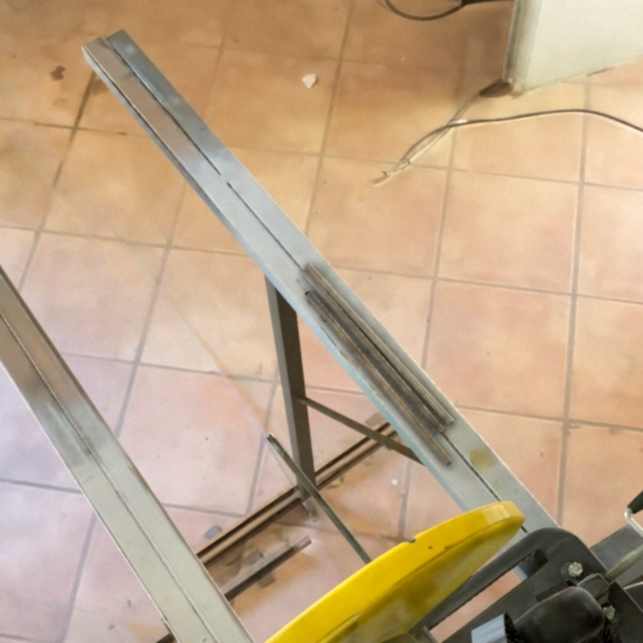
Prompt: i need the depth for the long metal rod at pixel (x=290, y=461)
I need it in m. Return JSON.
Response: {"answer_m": 1.19}

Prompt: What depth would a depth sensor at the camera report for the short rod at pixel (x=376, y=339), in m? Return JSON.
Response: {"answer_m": 1.32}

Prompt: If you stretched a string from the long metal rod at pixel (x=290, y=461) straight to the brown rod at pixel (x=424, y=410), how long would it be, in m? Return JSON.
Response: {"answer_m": 0.18}

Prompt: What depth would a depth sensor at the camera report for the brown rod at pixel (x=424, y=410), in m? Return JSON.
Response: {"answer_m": 1.28}

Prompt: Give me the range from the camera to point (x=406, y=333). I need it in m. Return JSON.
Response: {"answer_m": 2.40}

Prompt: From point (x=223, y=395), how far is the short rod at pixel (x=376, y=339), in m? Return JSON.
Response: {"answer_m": 1.06}

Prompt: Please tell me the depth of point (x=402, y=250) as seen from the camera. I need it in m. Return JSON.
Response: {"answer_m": 2.51}

